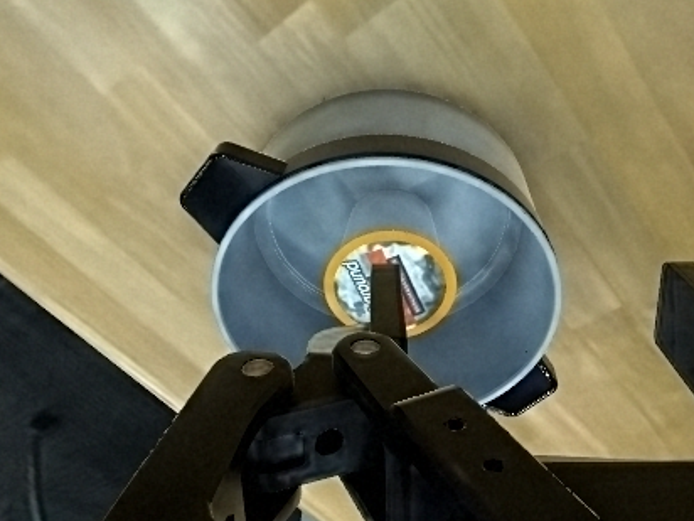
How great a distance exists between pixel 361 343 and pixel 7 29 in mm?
209

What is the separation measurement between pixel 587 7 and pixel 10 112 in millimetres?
228

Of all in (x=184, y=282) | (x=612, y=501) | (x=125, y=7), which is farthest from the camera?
(x=184, y=282)

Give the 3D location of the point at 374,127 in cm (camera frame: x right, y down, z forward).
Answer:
(0.9, -4.5, 22.0)

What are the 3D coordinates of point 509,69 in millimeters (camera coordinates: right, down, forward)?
(61, -72, 242)

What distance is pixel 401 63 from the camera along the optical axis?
0.797ft

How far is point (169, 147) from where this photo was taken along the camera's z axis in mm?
272

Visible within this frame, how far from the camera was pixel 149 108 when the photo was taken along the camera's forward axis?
26.2cm

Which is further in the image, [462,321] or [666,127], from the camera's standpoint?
[462,321]

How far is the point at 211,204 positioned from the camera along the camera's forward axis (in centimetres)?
22.0

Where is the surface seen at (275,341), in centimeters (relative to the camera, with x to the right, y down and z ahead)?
(-3.0, 3.3, 27.9)

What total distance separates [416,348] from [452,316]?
22 millimetres

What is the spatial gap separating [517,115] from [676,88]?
5.8 centimetres

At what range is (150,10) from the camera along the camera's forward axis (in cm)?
23.7

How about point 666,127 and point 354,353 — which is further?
point 666,127

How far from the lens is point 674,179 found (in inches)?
10.46

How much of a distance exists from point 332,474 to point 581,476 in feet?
0.15

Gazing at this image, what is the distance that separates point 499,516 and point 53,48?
0.24 metres

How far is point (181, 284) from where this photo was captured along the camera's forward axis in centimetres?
31.9

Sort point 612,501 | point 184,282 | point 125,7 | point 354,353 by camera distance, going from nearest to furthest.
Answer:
point 612,501 → point 354,353 → point 125,7 → point 184,282

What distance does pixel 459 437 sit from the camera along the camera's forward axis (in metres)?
0.09

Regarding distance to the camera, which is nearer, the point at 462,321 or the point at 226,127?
the point at 226,127

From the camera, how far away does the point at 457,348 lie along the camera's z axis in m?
0.29
